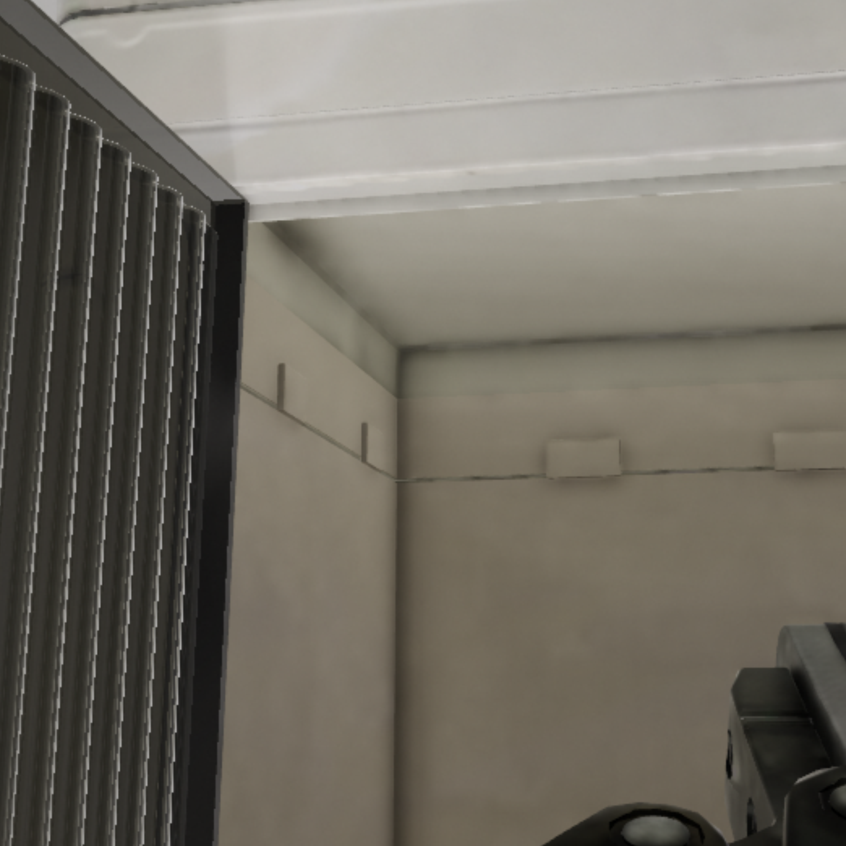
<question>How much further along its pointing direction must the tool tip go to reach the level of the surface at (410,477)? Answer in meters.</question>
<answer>That'd be 0.419 meters.</answer>
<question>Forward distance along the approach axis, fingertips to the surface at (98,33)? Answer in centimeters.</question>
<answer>That'd be 19.0 centimeters.</answer>
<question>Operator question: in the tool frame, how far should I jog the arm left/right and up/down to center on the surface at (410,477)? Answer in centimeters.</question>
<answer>You'd move 7.4 centimeters to the left and 9.7 centimeters down.</answer>
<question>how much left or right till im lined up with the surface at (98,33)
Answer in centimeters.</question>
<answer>Looks like 12.8 centimeters to the left.</answer>
